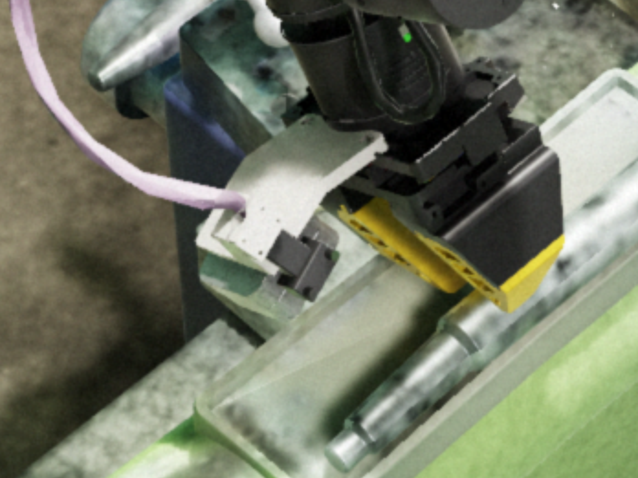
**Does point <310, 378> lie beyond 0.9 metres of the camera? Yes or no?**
yes

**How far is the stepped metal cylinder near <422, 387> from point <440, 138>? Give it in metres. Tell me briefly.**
roughly 0.11 metres

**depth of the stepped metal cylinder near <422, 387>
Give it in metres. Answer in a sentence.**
The depth is 1.36 metres.

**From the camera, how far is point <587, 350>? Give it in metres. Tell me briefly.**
1.42 metres.

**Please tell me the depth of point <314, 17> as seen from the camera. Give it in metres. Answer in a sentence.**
Point <314, 17> sits about 1.29 metres away.

